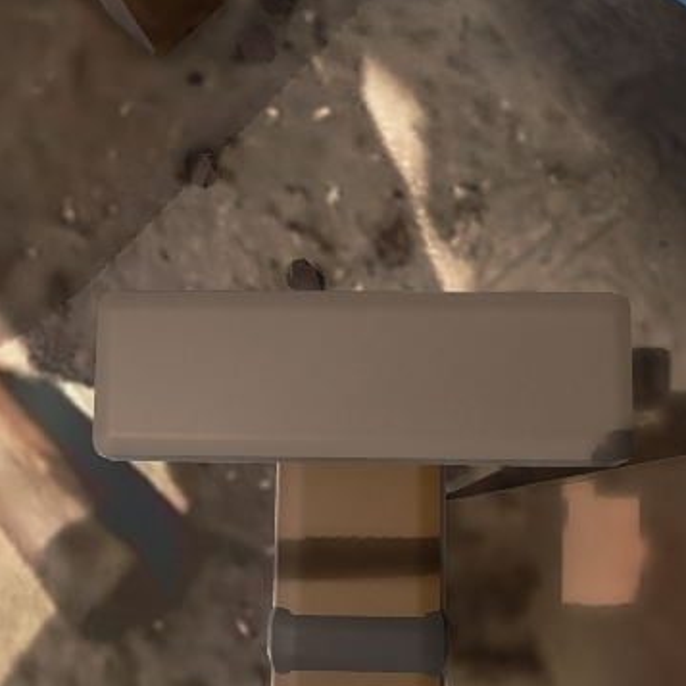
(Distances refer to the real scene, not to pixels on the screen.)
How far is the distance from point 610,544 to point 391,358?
0.374ft

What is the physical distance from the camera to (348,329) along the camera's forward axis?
86mm

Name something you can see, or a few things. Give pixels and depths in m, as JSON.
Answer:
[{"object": "hammer", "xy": [398, 394], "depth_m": 0.083}]

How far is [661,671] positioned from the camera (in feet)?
0.480

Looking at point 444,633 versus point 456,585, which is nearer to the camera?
point 444,633

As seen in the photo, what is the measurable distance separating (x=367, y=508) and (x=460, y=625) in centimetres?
9.1

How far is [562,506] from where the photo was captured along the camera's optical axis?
16.0cm

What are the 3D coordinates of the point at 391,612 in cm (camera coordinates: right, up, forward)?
(0.7, -3.9, 7.9)

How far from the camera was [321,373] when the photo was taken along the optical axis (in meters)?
0.084

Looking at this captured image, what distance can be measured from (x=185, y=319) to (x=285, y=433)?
0.073ft

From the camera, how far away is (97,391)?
87 millimetres

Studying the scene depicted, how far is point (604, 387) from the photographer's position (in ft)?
0.267

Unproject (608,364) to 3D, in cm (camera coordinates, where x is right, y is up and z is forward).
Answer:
(3.8, -0.3, 8.2)

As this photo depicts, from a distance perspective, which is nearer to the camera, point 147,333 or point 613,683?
point 147,333

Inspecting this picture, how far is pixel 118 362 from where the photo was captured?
3.42 inches

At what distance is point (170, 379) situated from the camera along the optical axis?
3.37 inches
